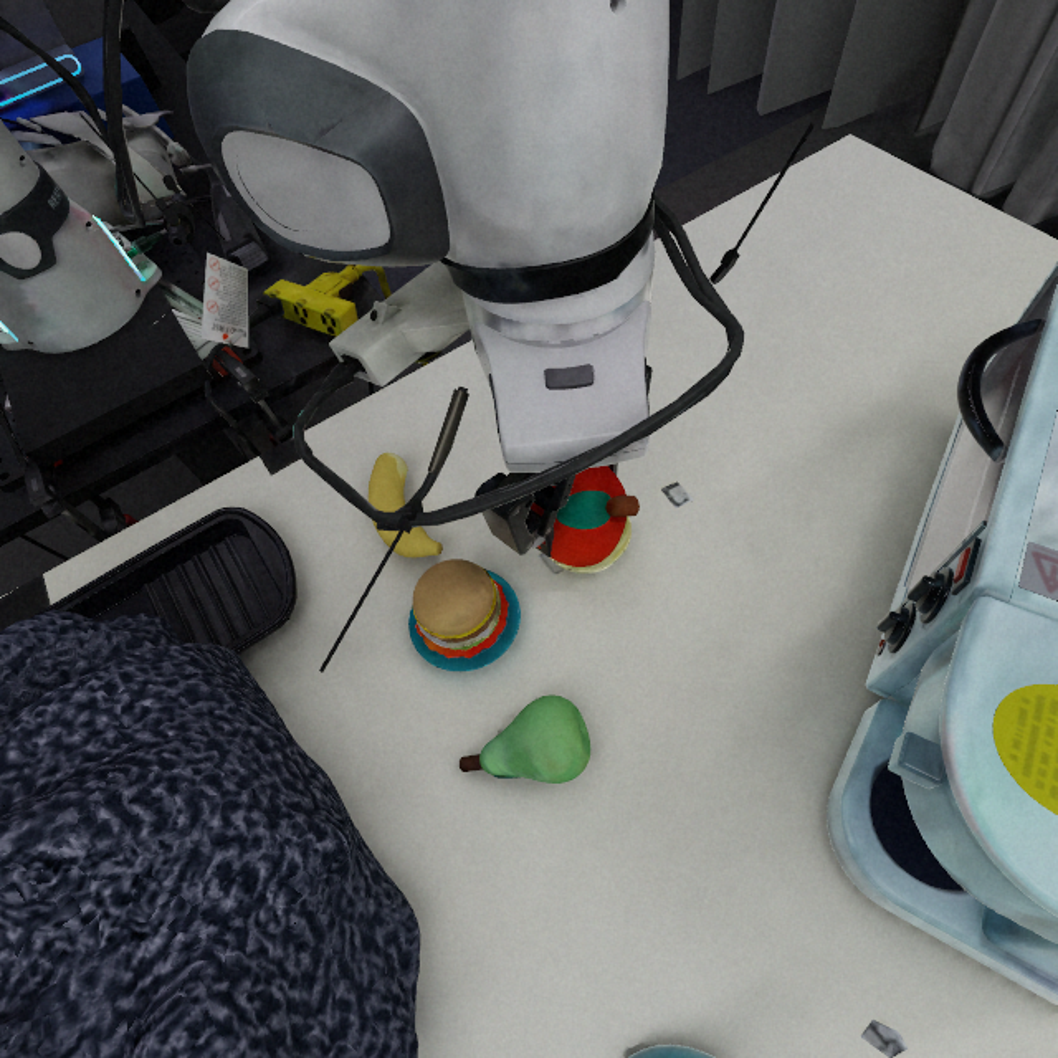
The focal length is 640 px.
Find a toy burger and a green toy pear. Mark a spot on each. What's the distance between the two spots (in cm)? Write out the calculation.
Toy burger: at (468, 594), depth: about 50.8 cm
Green toy pear: at (534, 749), depth: about 45.6 cm
Difference in the image plane: about 11.7 cm
Depth difference = 50.8 - 45.6 = 5.2 cm
Distance = sqrt(difference in the image plane^2 + depth difference^2) = sqrt(11.7^2 + 5.2^2) = 12.8 cm
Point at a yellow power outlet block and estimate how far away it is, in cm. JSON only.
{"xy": [319, 308], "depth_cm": 71.9}
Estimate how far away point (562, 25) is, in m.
0.176
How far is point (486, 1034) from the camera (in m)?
0.423
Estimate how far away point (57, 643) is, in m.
0.421
